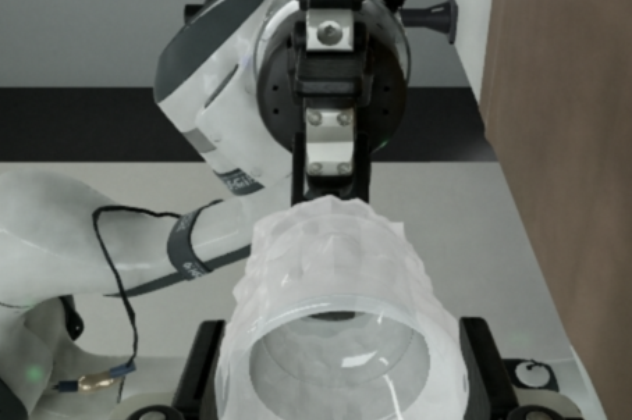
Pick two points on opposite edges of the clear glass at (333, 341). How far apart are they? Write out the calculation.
Actual size ≈ 5.5 cm
Edges: (228, 322), (466, 367)
Apparent size = √((466 - 228)² + (367 - 322)²) = 242 px
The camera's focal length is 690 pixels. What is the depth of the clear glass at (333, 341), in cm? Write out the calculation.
Distance from the camera = focal length × actual size / apparent size = 690 × 5.5 / 242 = 15.7 cm
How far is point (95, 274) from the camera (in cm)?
55.2
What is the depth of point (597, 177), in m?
0.558
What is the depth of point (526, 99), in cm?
76.5
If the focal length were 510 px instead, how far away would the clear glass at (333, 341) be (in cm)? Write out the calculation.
Distance from the camera = focal length × actual size / apparent size = 510 × 5.5 / 242 = 11.6 cm
